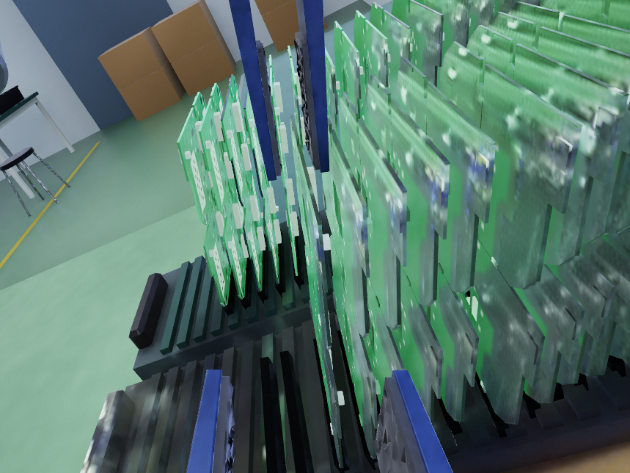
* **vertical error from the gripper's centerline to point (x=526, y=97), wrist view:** up: 2.5 inches
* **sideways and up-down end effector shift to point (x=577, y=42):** right: 4.0 inches, then up: 3.1 inches
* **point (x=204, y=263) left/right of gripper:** left
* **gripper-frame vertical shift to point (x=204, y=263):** down: 6.7 inches
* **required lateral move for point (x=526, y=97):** right
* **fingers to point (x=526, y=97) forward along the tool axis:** 2.9 inches
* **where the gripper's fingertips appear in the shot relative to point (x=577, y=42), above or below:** below
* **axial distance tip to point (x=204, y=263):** 13.8 inches
